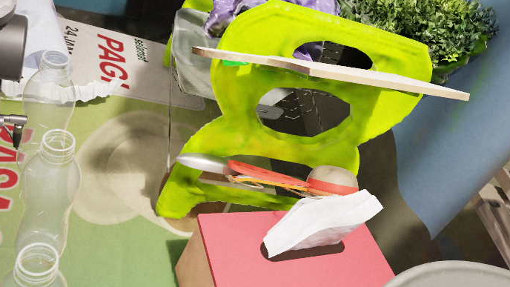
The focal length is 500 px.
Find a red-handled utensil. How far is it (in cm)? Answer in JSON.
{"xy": [210, 165], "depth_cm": 68.0}
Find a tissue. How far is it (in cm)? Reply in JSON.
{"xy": [337, 217], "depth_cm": 62.3}
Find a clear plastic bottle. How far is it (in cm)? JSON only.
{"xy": [44, 202], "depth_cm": 55.5}
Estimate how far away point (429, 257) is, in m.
0.902
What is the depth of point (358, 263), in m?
0.694
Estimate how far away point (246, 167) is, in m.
0.679
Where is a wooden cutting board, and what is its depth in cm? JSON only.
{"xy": [410, 87], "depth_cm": 50.2}
